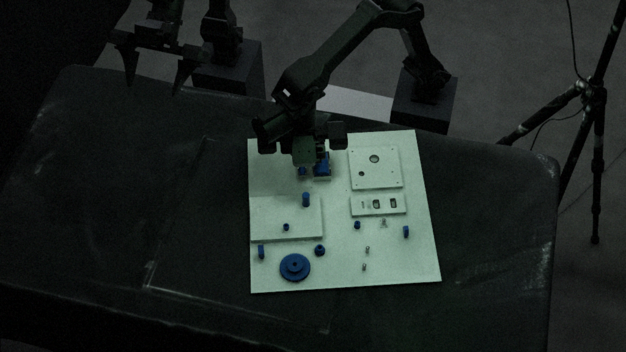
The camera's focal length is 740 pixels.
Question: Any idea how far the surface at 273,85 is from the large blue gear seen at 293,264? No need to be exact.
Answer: Going straight from the surface at 273,85 to the large blue gear seen at 293,264 covers 1.4 m.

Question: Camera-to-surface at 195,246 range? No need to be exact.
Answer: From the lens, the surface at 195,246 is about 1.5 m away.

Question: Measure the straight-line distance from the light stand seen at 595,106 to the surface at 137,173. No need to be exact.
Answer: In the real scene, the light stand seen at 595,106 and the surface at 137,173 are separated by 1.0 m, point to point.

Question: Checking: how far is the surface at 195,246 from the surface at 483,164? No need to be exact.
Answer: The actual distance between the surface at 195,246 and the surface at 483,164 is close to 0.7 m.

